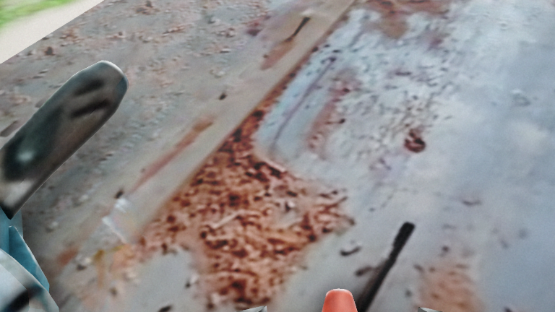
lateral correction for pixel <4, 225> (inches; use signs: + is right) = -7.1
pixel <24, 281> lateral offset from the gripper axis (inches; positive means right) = -5.8
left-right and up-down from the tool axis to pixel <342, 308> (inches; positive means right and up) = (0.1, -0.8)
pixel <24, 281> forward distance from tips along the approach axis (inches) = 1.8
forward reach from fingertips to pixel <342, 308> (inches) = 3.0
